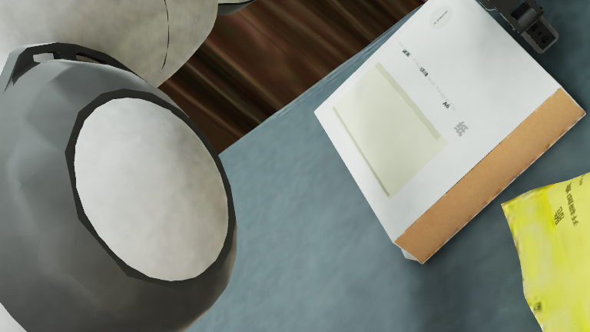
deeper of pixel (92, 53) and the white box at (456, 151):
The white box at (456, 151).
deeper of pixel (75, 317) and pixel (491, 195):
Pixel (491, 195).
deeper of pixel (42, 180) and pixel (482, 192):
Pixel (482, 192).
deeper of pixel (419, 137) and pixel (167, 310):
Pixel (419, 137).
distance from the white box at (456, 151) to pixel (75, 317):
21 in.
